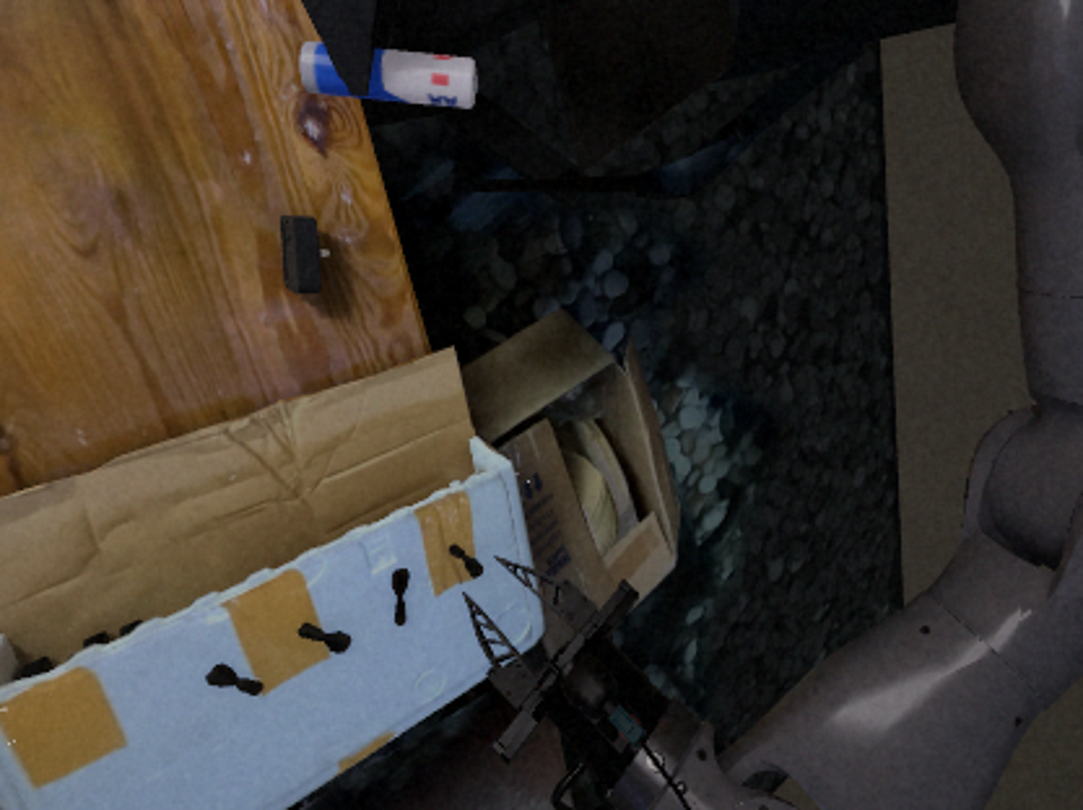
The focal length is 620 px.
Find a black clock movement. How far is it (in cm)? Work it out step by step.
Location: (294, 273)
Edges: (305, 216), (305, 293)
Apparent span = 293 - 216 = 77 px
Real span ≈ 5.6 cm
Distance from the camera = focal length · real span / apparent span = 620 · 5.6 / 77 = 45.1 cm
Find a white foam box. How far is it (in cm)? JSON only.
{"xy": [76, 798], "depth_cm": 40.5}
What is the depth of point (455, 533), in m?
0.54
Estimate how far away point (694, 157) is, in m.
0.94
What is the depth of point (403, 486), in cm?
58.3
